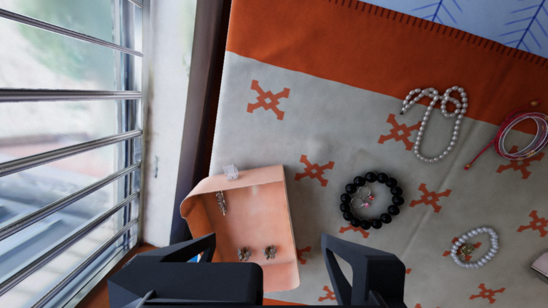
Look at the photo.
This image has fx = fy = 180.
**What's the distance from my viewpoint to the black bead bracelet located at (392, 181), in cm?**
24.3 cm

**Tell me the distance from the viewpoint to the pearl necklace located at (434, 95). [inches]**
8.6 in

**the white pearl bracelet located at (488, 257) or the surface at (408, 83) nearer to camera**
the surface at (408, 83)

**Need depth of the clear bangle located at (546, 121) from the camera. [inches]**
8.7 in

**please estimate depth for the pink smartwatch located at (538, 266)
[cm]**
29.0 cm

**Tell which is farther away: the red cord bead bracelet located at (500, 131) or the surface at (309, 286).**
the surface at (309, 286)

